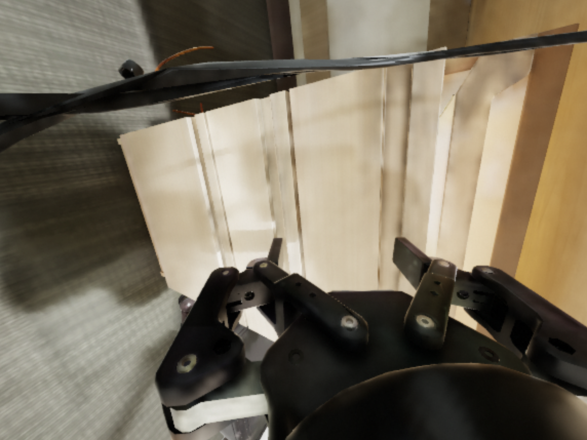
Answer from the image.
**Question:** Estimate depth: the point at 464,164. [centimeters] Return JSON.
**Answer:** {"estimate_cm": 14.8}

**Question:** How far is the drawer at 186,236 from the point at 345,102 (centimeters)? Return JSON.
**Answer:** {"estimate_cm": 39.0}

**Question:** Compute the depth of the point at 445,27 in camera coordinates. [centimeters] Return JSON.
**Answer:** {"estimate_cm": 54.7}

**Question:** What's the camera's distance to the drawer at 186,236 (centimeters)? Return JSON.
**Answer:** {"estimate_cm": 42.6}

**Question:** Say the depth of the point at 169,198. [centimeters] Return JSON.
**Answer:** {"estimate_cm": 41.3}

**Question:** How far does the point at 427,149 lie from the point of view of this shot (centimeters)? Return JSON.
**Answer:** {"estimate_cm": 15.6}

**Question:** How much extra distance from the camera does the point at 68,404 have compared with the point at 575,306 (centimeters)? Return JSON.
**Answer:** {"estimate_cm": 38.9}

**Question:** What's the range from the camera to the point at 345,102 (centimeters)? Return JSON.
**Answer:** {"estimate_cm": 17.8}

